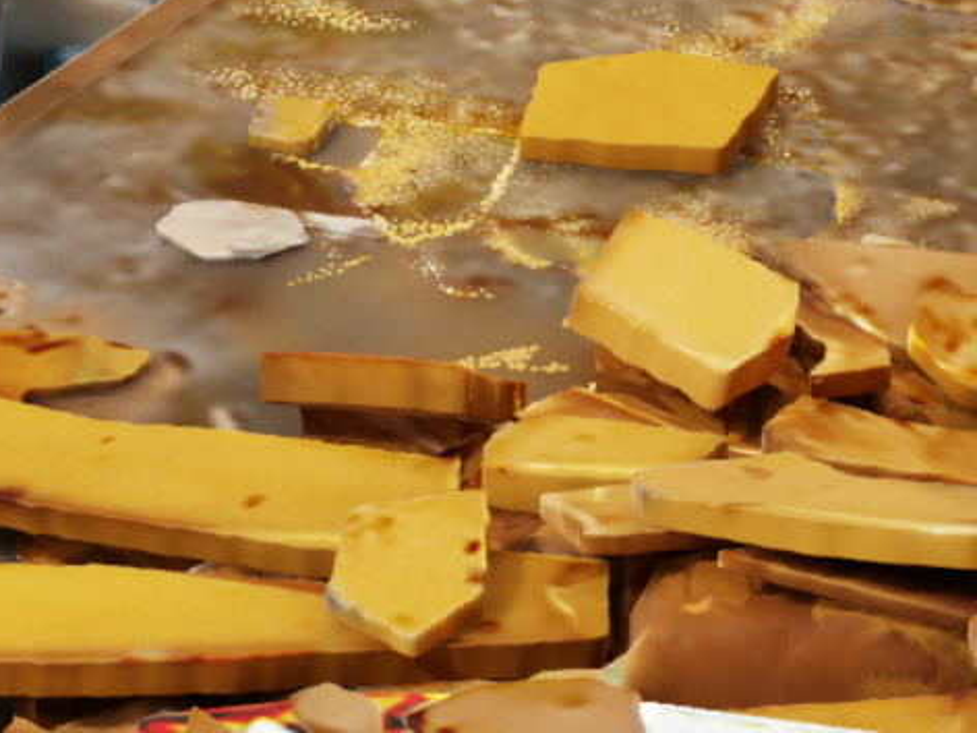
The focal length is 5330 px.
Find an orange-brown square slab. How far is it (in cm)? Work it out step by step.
Position in the image: (305, 369)
Edge pixels: (260, 374), (527, 395)
Size in the image = √((527 - 260)² + (395 - 374)²) = 268 px
Actual size ≈ 6.2 cm
Depth = focal length · actual size / size in the image = 5330 · 6.2 / 268 = 123.3 cm
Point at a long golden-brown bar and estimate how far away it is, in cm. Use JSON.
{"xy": [38, 647], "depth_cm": 109.9}
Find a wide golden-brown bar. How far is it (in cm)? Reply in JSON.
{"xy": [237, 481], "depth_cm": 115.1}
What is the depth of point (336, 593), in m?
1.09
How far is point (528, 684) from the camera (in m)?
1.07
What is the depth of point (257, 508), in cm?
113.9
